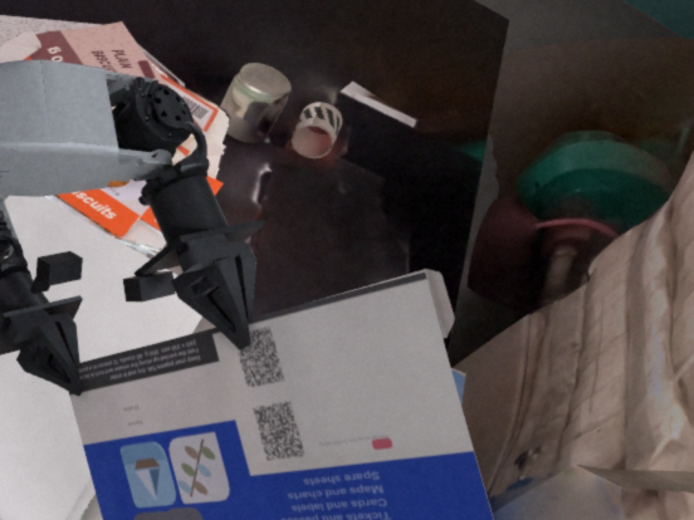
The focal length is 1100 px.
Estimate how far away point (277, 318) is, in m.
0.932
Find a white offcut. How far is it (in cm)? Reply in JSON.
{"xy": [361, 93], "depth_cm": 248.3}
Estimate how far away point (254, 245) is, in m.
2.066
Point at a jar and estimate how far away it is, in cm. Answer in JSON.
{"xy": [250, 93], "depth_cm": 215.0}
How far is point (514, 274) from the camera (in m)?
2.686
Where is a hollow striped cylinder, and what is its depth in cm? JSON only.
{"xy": [322, 145], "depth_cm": 229.5}
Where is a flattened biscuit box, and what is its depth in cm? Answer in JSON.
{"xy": [3, 30], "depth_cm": 196.2}
